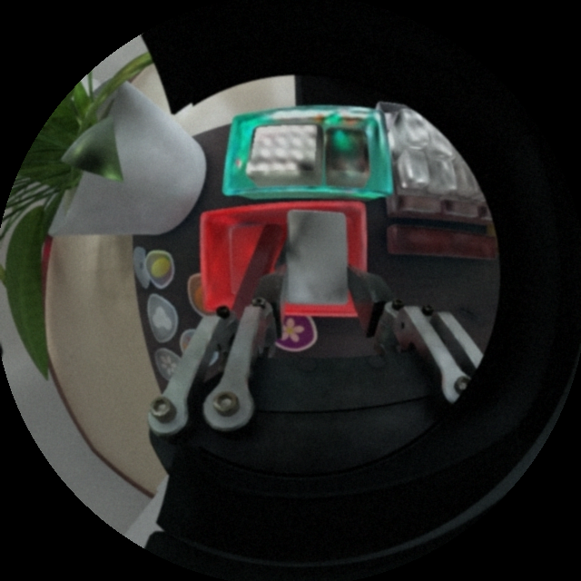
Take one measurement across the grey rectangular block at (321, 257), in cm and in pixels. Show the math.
True size ~ 4.0 cm
Edges: (286, 257), (347, 257)
Size in the image = 347 - 286 = 61 px
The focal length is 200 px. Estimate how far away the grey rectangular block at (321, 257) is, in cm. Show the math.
Distance from the camera = focal length * true size / size in the image = 200 * 4.0 / 61 = 13.1 cm
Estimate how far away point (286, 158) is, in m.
0.155
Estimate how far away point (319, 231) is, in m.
0.131
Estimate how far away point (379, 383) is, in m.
0.043
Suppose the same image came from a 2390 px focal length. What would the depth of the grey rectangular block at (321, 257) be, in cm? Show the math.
Distance from the camera = focal length * true size / size in the image = 2390 * 4.0 / 61 = 156.7 cm
